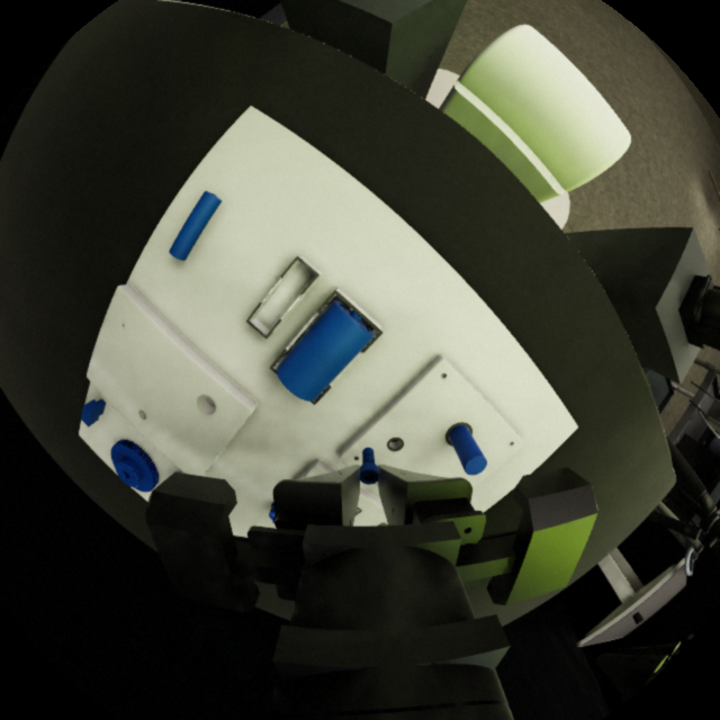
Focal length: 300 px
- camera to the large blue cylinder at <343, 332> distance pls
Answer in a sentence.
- The depth of the large blue cylinder at <343, 332> is 16.6 centimetres.
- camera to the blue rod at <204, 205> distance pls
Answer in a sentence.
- The depth of the blue rod at <204, 205> is 15.9 centimetres.
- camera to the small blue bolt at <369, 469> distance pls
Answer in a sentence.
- The depth of the small blue bolt at <369, 469> is 17.3 centimetres.
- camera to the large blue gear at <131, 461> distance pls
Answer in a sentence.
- The depth of the large blue gear at <131, 461> is 22.4 centimetres.
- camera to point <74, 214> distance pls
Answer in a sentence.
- The depth of point <74, 214> is 16.9 centimetres.
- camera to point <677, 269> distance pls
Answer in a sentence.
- The depth of point <677, 269> is 18.2 centimetres.
